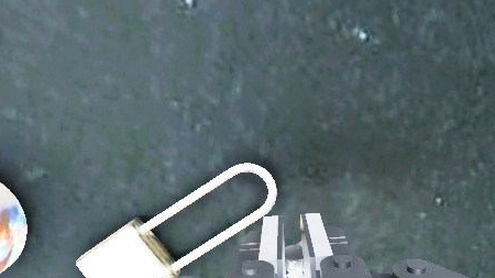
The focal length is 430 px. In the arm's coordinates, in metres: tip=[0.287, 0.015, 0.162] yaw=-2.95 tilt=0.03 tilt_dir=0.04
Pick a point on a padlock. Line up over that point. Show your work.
Padlock: pixel (132, 245)
Going straight down, the gripper lands at: (292, 185)
Offset right in the image ≈ -0.081 m
Offset up in the image ≈ -0.023 m
Image right, in the arm's axes = (cos(yaw), sin(yaw)) = (cos(-2.95), sin(-2.95)) = (-0.982, -0.190)
Image up, in the arm's axes = (-sin(yaw), cos(yaw)) = (0.190, -0.982)
Move = offset right × image right + offset up × image up = -0.081 × (-0.982, -0.190) + (-0.023) × (0.190, -0.982) = (0.075, 0.038) m
Target = tip + move = (0.287, 0.015) + (0.075, 0.038) = (0.362, 0.053) m
Distance to move = √(0.075² + 0.038²) = 0.084 m
Lined up already (within 0.02 m)? 0.084 ≥ 0.02, so no
